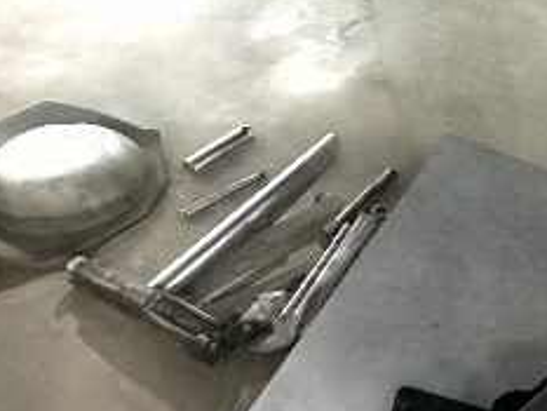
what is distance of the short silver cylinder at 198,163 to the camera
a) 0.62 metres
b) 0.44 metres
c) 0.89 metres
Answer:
a
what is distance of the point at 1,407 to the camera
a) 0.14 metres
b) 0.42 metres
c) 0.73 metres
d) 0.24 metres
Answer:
b
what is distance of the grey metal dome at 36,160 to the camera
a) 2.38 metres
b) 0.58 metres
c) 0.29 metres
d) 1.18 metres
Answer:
b
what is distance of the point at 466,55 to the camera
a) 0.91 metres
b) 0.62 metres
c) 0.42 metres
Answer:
a
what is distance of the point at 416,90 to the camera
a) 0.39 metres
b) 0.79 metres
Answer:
b
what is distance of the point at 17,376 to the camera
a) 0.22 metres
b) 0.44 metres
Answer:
b
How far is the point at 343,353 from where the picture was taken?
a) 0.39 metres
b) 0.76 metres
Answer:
a
